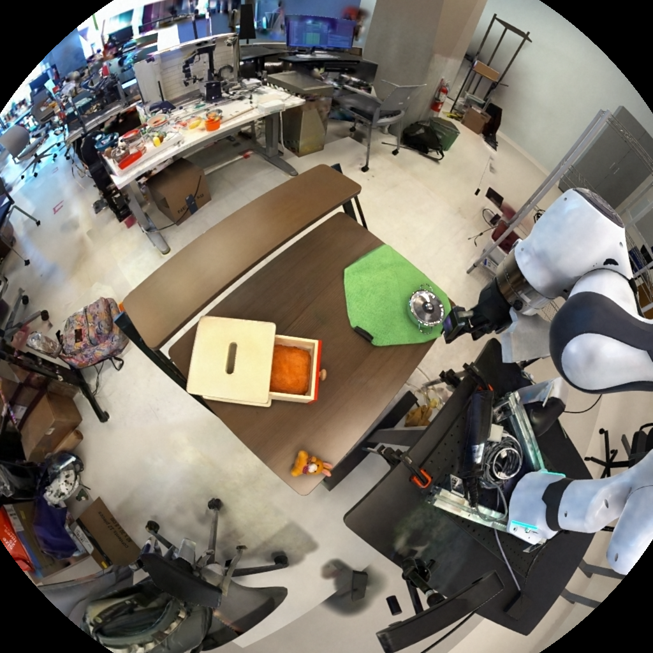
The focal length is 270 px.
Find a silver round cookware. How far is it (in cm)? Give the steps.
Pixel: (435, 308)
Endpoints: (413, 294), (441, 322)
Size in the image = sqrt((441 - 413)**2 + (322 - 294)**2) = 40 px
Real size ~ 9.7 cm
Depth = focal length * real size / size in the image = 270 * 9.7 / 40 = 65.5 cm
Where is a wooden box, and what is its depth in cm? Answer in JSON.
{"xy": [220, 354], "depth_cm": 45.4}
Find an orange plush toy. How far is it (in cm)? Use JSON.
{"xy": [302, 465], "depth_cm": 47.7}
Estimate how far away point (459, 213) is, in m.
1.889
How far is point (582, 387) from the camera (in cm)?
16.4
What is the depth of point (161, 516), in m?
0.917
